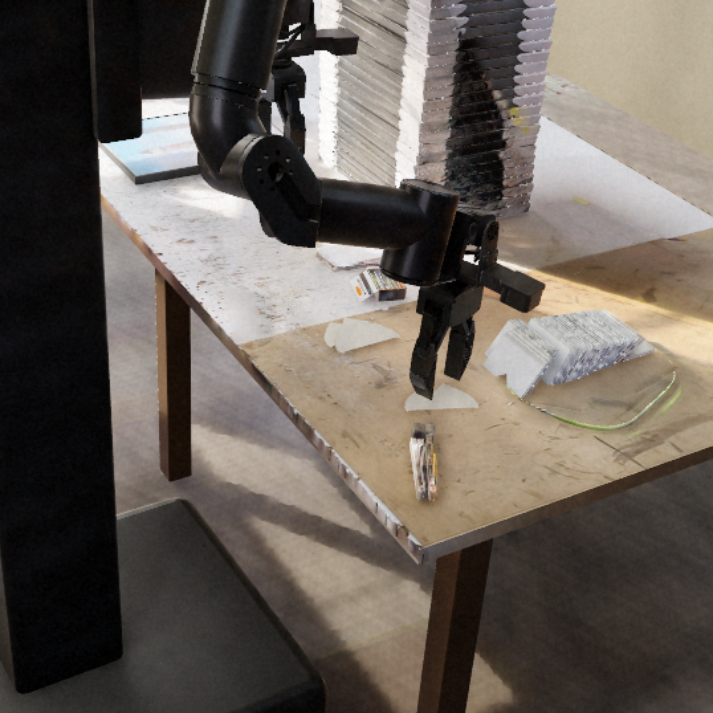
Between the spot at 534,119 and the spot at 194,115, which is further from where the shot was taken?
The spot at 534,119 is the more distant one.
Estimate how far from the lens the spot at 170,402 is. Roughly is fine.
Depth: 2.7 metres.
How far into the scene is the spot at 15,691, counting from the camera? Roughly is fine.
Close to 2.0 metres.
